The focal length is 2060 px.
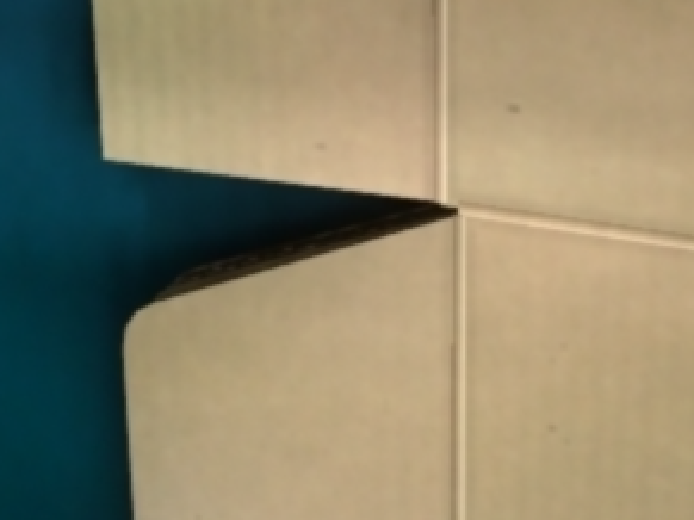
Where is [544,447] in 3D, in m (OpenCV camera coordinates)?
(0.028, 0.026, 0.287)

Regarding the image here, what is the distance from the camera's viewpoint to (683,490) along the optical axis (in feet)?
0.919

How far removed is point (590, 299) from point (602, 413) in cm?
1.7

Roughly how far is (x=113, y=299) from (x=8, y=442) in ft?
0.122

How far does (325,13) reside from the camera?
276 mm

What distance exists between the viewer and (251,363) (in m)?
0.300

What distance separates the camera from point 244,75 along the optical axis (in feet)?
0.931

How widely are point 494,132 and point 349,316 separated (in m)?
0.037

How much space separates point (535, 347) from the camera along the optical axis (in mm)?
282

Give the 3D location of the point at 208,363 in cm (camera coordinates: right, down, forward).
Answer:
(-2.0, 1.5, 30.2)

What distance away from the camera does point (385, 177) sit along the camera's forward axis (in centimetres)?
28.2

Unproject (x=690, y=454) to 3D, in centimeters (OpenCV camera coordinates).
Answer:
(4.7, 2.6, 27.8)

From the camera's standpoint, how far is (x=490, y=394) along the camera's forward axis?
0.288 meters

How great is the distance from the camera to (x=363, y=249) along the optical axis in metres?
0.287

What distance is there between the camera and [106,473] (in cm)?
34.1
